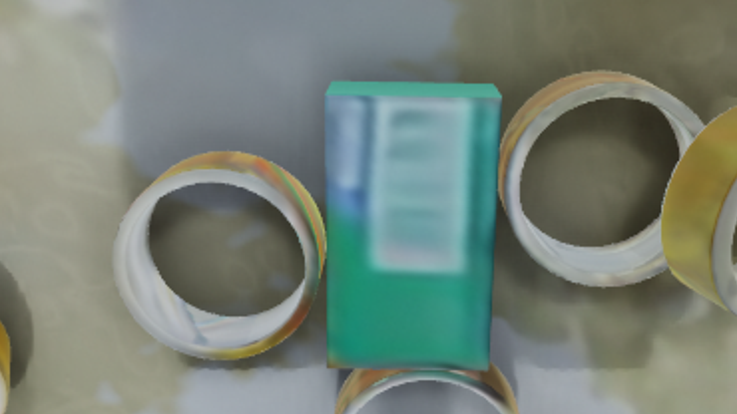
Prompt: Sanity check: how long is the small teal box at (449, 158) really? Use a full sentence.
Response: Based on the photo, the length of the small teal box at (449, 158) is estimated at 51 mm.

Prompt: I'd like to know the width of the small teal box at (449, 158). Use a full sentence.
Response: The small teal box at (449, 158) is roughly 29 mm across.

